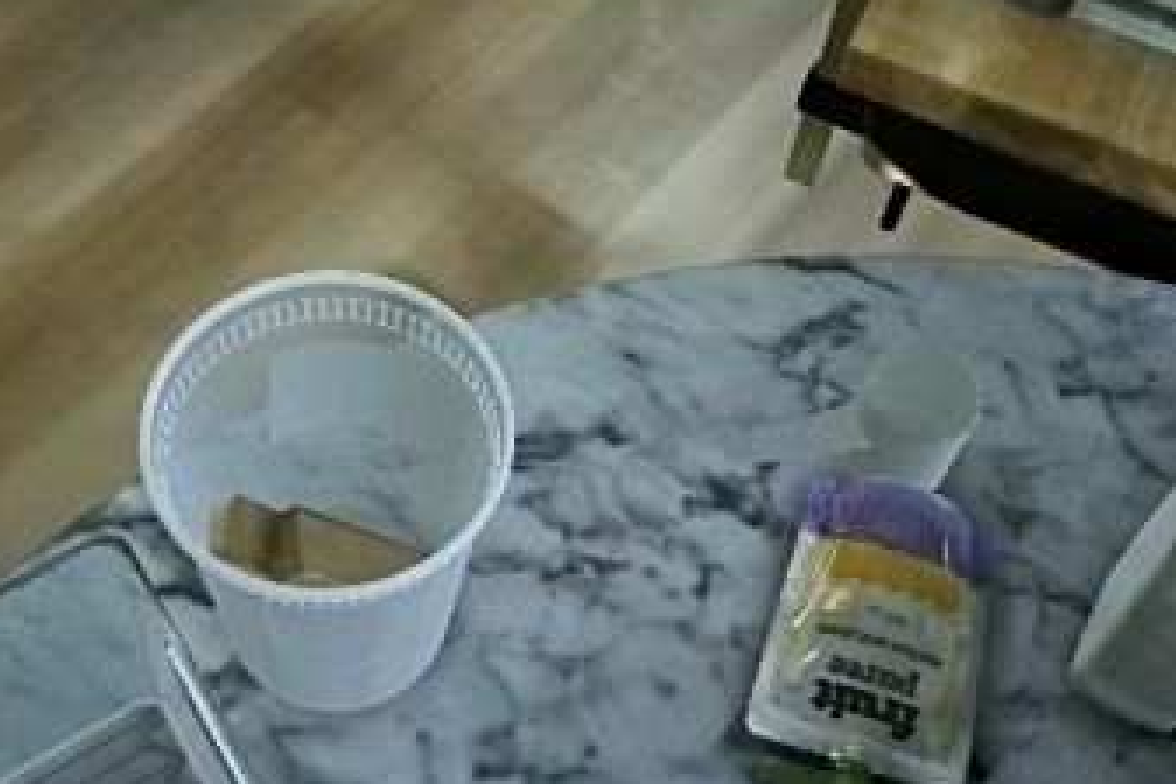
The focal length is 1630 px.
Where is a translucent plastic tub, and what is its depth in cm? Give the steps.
Pixel: (397, 386)
Endpoints: (242, 290), (442, 640)
Span in pixels = sqrt((442 - 242)**2 + (640 - 290)**2) = 403 px
Real span ~ 14.1 cm
Depth = focal length * real span / span in pixels = 1630 * 14.1 / 403 = 57.0 cm
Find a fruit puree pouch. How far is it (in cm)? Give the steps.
Pixel: (880, 572)
Endpoints: (850, 771), (921, 486)
Span in pixels = sqrt((921 - 850)**2 + (771 - 486)**2) = 294 px
Real span ~ 11.1 cm
Depth = focal length * real span / span in pixels = 1630 * 11.1 / 294 = 61.5 cm
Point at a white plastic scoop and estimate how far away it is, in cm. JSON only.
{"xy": [904, 393], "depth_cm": 63.0}
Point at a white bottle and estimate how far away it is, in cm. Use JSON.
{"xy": [1153, 628], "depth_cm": 54.6}
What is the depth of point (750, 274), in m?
0.723
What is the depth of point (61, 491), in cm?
146.5
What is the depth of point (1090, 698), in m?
0.611
